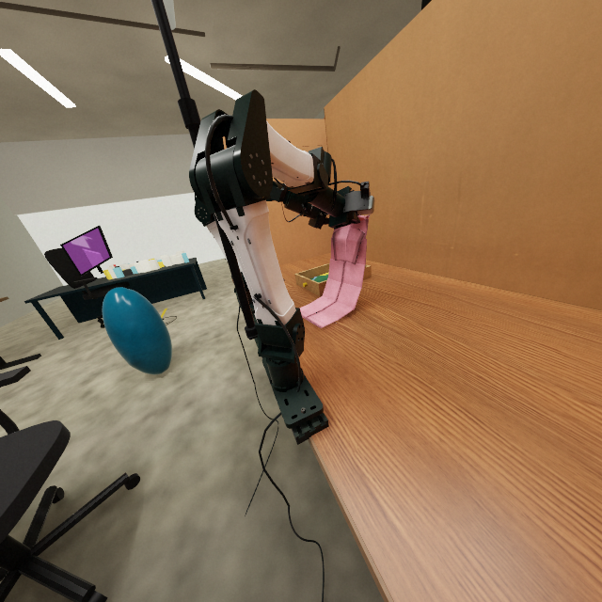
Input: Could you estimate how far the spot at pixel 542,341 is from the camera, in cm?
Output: 45.5 cm
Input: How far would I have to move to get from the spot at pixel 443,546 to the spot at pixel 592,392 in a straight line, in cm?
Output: 36.2 cm
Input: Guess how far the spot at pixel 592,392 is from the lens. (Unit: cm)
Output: 34.0 cm
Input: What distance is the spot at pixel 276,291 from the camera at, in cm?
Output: 34.6 cm
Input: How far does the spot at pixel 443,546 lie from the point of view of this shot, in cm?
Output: 22.0 cm
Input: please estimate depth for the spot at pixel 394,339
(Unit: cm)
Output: 54.4 cm
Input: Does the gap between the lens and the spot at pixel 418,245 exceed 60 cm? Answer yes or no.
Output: yes
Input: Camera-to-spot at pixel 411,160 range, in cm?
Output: 83.8 cm
